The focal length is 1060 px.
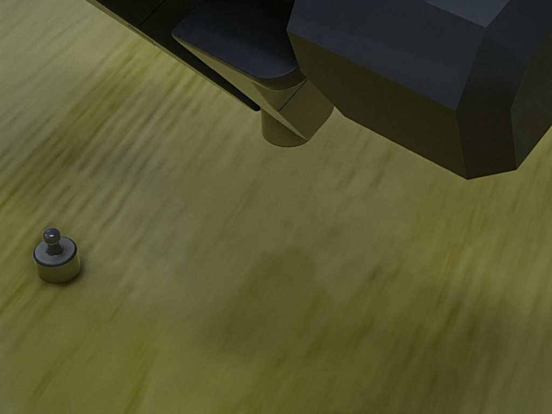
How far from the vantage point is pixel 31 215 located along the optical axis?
0.299 meters

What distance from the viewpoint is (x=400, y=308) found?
0.270 meters

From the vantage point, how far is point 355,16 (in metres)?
0.163

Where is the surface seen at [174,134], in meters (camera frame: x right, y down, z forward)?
(-0.031, -0.022, 0.326)

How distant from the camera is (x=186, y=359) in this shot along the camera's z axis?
259 mm

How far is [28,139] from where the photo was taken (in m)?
0.325

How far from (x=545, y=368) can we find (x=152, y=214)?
0.115m

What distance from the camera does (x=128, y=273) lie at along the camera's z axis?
0.282 m

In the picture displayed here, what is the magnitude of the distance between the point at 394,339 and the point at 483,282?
0.103 ft

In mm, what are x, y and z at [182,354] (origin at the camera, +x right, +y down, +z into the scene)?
(-23, 36, 260)

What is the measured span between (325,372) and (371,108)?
10.0cm

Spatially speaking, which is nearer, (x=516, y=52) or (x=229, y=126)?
(x=516, y=52)

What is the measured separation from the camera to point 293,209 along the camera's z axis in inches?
11.78

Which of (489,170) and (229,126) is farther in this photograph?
(229,126)

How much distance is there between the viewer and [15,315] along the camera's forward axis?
0.889ft

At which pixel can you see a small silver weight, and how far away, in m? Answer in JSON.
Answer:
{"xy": [56, 266], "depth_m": 0.274}

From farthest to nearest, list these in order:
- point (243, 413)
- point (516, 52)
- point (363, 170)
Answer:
1. point (363, 170)
2. point (243, 413)
3. point (516, 52)

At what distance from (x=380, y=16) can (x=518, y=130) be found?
27mm
